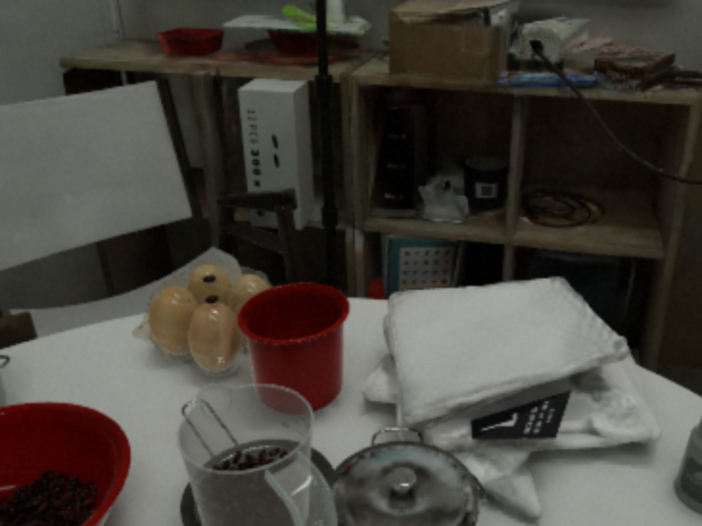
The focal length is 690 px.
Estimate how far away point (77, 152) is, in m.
1.389
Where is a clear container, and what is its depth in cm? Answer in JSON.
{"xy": [217, 434], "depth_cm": 46.8}
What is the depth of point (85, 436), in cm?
48.5
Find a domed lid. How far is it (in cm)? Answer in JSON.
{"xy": [411, 490], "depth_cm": 43.5}
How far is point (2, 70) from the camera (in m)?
1.421
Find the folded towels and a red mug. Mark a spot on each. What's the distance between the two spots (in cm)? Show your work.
Folded towels: at (444, 367), depth ≈ 53.9 cm
Red mug: at (305, 350), depth ≈ 54.2 cm
Offset across the image ≈ 10.9 cm
Depth offset = 54.2 - 53.9 = 0.3 cm
Total distance = sqrt(offset across the image^2 + depth offset^2) = sqrt(10.9^2 + 0.3^2) = 10.9 cm
